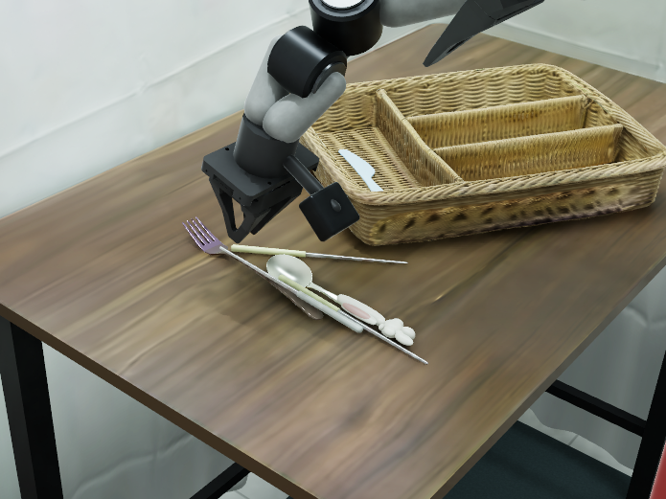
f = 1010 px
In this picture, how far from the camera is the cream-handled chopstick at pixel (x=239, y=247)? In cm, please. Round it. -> 107
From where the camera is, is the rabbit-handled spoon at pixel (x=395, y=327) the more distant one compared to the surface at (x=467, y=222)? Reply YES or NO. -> NO.
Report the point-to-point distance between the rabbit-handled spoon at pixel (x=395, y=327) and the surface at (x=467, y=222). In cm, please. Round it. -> 21
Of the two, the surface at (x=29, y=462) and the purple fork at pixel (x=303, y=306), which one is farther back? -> surface at (x=29, y=462)
